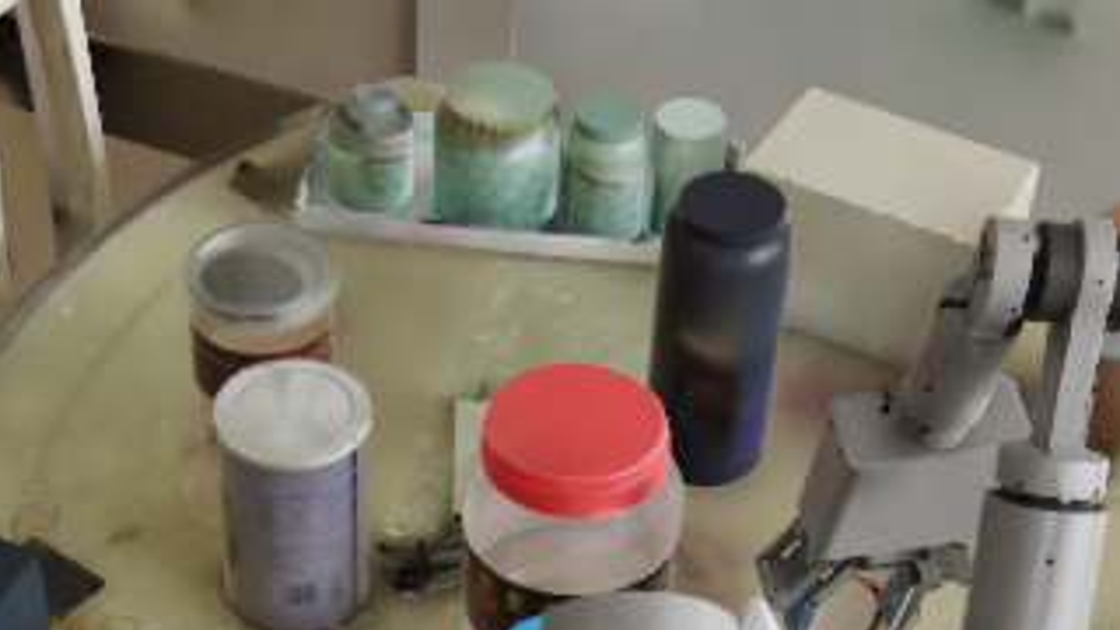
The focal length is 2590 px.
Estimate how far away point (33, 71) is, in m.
2.23
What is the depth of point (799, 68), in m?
2.96
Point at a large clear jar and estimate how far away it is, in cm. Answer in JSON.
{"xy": [551, 432], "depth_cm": 163.1}
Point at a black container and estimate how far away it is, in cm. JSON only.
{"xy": [715, 446], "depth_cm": 185.7}
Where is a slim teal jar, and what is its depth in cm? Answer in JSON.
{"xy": [614, 117], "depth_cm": 201.2}
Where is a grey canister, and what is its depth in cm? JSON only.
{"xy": [313, 572], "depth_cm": 173.9}
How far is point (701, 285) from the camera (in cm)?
175.8
